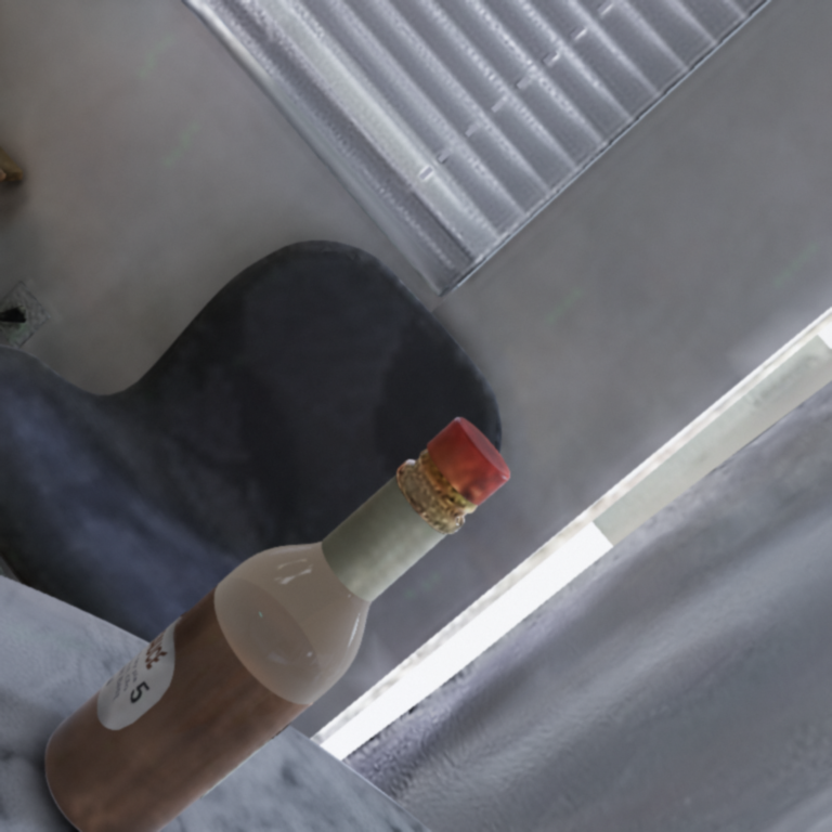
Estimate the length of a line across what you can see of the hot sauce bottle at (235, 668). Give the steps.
Actual span ≈ 16.0 cm
Endpoints: (67, 818), (448, 481)
Apparent span = sqrt((448 - 67)^2 + (818 - 481)^2) = 509 px
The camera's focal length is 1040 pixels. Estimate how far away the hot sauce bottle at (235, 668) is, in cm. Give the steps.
Distance from the camera = focal length * actual span / apparent span = 1040 * 16.0 / 509 = 32.7 cm
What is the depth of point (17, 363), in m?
1.108
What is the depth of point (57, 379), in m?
1.172
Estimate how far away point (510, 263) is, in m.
1.430
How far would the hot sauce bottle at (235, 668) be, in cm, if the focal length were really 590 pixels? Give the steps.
Distance from the camera = focal length * actual span / apparent span = 590 * 16.0 / 509 = 18.5 cm
